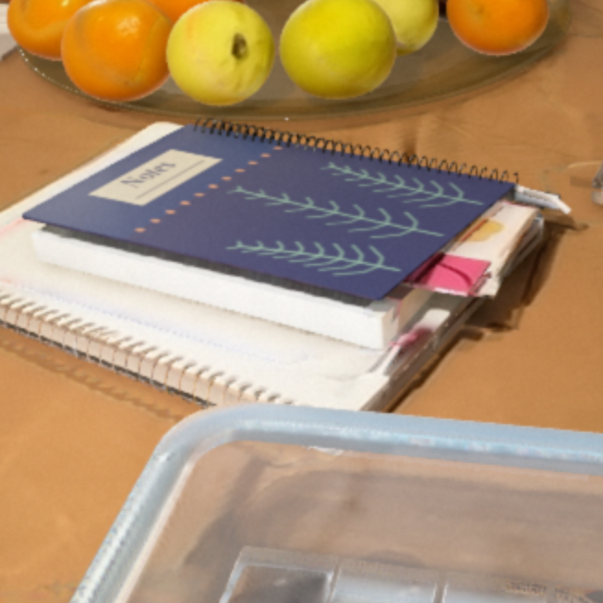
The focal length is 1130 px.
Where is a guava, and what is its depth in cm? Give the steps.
Location: (233, 39)
Endpoints: (166, 52), (274, 52)
Span in the image = 274 - 166 = 108 px
Actual span ≈ 7.0 cm
Distance from the camera = focal length * actual span / span in the image = 1130 * 7.0 / 108 = 73.2 cm
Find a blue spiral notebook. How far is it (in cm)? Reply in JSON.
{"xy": [183, 220], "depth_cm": 55.7}
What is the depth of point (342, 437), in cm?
37.8
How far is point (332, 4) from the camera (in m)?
0.717
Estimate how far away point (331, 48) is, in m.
0.709
